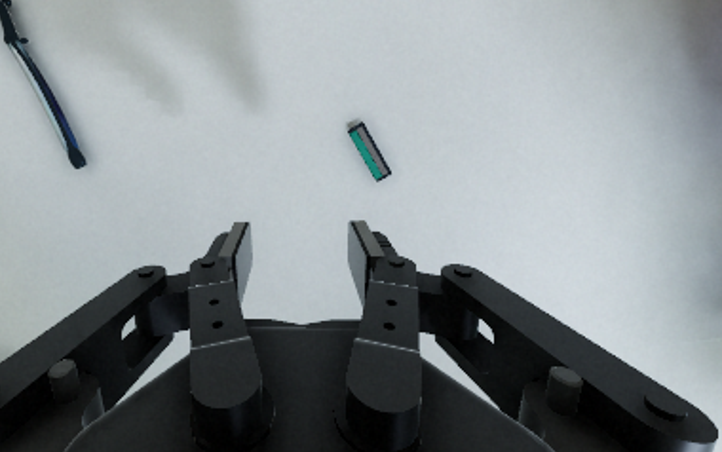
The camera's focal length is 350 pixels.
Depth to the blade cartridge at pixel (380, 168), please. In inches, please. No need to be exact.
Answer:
Somewhere near 9 inches.
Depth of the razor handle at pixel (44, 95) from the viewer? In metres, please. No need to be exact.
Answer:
Roughly 0.17 metres from the viewpoint.
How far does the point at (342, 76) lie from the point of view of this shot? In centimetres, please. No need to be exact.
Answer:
Maybe 21 centimetres.
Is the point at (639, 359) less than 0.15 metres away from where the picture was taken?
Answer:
No.
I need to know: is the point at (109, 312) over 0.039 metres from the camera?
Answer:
Yes.
